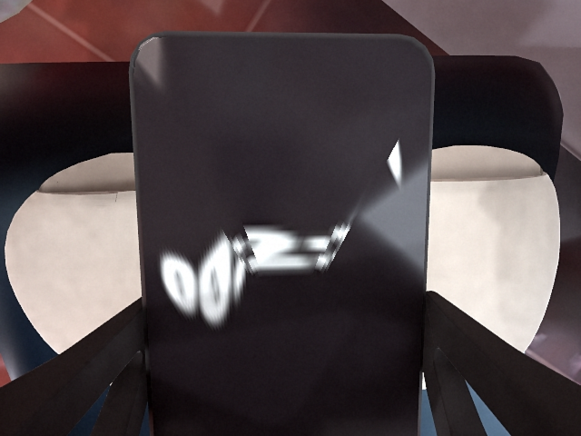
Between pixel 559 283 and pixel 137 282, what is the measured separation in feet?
2.308

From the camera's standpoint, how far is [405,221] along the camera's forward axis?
10.5cm

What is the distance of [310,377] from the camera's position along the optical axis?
0.357 feet

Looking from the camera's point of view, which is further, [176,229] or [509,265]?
[509,265]

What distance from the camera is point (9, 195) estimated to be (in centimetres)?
28.1

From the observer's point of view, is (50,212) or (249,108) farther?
(50,212)

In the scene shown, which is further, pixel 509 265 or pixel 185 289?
pixel 509 265

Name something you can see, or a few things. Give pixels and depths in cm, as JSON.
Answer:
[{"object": "phone", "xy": [298, 169], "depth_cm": 10.1}]

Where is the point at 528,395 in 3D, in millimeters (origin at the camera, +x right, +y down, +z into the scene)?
(37, 27, 66)

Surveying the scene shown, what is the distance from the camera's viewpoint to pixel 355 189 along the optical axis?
103 mm

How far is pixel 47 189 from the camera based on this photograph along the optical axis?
256mm

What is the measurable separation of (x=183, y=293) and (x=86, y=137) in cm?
21.6

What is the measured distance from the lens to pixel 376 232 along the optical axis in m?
0.105

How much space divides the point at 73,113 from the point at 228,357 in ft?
0.762

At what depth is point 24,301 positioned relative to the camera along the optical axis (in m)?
0.257

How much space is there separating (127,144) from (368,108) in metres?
0.220

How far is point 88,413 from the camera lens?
1.063 ft

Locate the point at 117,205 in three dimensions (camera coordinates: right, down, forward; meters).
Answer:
(-0.092, -0.006, 0.224)
